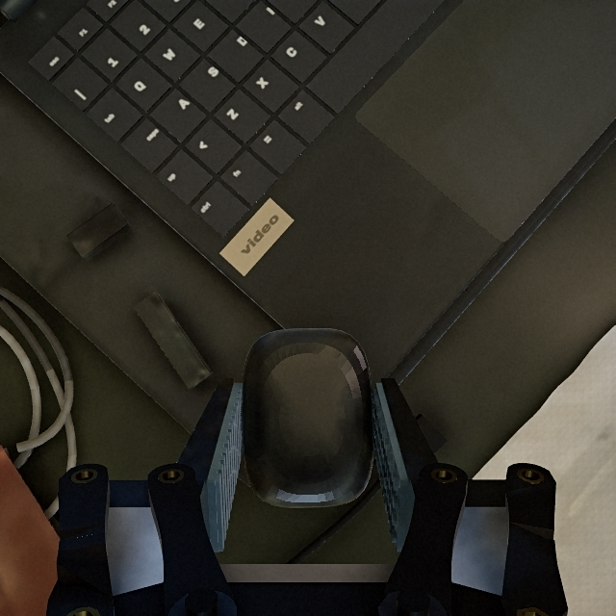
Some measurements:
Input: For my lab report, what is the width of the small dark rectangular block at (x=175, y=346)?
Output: 1.2 centimetres.
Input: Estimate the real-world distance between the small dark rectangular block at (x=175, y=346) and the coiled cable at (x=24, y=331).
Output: 8.1 centimetres.
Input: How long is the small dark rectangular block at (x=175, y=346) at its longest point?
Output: 4.2 centimetres.
